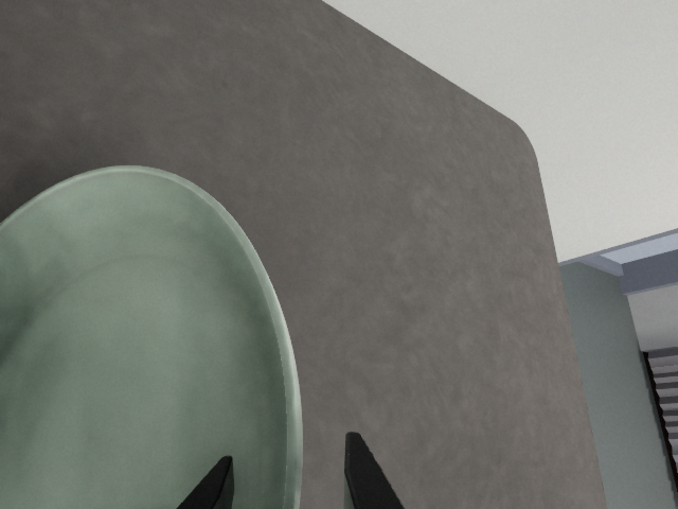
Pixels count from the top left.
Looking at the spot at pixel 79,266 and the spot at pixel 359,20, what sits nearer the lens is the spot at pixel 79,266.
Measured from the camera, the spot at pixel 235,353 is 156 millimeters away.
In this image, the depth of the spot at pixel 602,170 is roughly 840 millimeters.
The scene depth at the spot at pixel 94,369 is 182 millimeters.
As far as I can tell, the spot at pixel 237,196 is 352 millimeters from the camera.
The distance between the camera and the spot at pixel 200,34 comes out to 374 millimeters.
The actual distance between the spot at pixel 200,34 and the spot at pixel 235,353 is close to 304 millimeters.
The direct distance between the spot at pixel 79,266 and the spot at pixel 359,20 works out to 418 millimeters.
